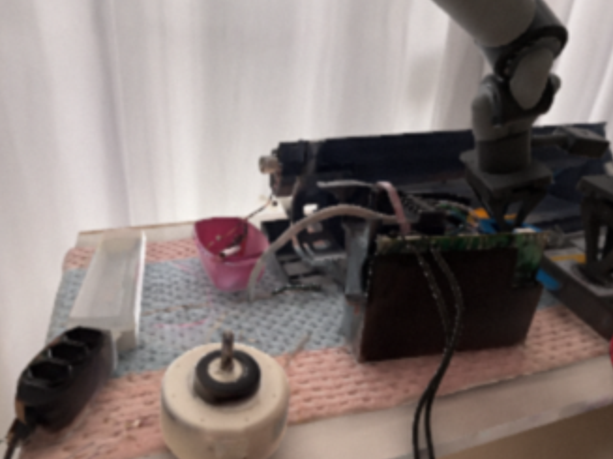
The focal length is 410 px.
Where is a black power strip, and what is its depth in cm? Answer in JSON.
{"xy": [75, 368], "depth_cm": 31.3}
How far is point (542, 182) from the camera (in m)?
0.47
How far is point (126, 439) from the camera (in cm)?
30.0
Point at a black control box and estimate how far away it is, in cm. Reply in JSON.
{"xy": [450, 293], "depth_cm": 36.4}
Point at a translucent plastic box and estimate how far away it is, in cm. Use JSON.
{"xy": [117, 272], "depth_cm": 44.7}
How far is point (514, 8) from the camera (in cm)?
34.1
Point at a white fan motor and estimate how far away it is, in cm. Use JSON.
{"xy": [218, 401], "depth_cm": 26.3}
